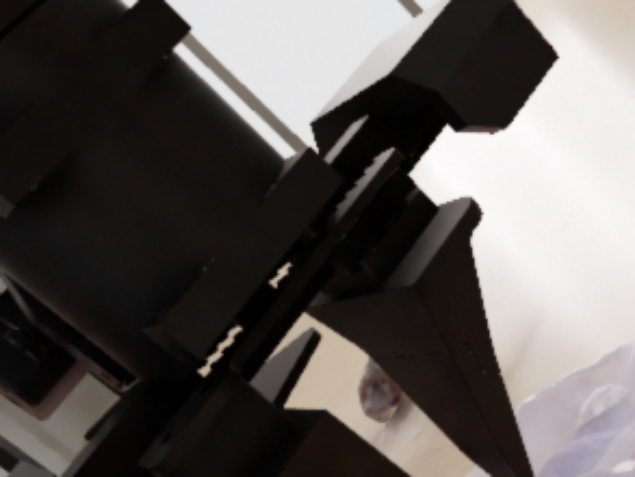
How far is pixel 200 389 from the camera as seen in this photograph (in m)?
0.18

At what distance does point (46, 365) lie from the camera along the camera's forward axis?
227 mm

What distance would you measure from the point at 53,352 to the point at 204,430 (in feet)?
0.23

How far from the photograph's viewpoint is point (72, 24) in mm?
170

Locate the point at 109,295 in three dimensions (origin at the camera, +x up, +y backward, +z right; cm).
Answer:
(-1.1, -17.5, -3.9)

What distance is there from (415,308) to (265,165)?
0.04m

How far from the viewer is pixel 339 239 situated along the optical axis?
197 mm

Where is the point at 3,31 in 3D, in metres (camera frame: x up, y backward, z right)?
(0.035, -0.165, -0.053)

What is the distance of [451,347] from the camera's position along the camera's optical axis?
0.647 ft

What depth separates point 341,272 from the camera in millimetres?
209

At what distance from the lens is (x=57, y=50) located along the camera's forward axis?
0.548ft

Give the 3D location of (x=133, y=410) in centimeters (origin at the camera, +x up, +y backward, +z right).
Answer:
(-3.5, -18.5, -3.7)

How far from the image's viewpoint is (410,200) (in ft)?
0.69

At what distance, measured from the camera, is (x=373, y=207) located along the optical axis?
210 mm
